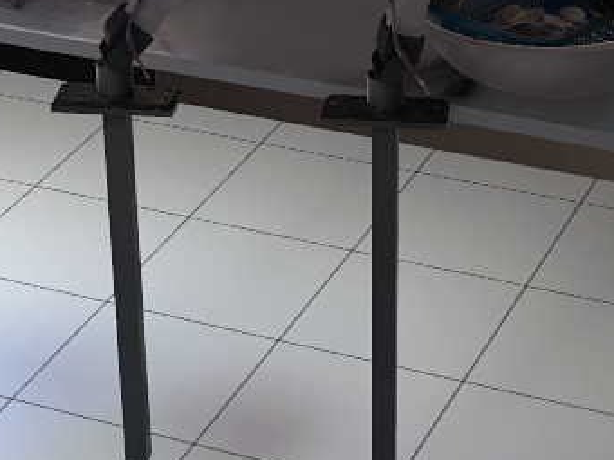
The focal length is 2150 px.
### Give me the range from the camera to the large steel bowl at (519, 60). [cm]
355cm

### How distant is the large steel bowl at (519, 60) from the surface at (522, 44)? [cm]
3cm

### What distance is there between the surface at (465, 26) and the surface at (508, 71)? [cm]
12cm

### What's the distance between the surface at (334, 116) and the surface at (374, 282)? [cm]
33cm

